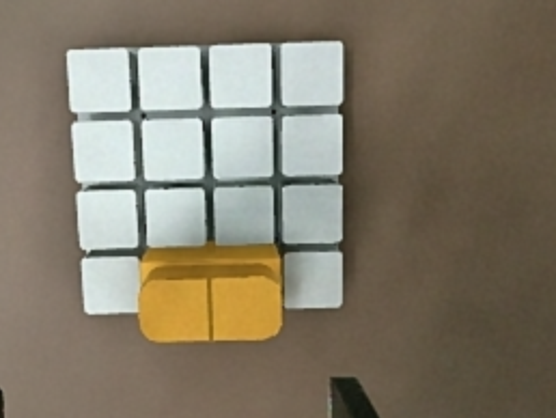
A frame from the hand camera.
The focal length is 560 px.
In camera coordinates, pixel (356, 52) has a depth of 27.8 cm.
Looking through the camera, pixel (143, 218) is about 27.4 cm away.
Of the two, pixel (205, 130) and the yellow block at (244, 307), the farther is pixel (205, 130).
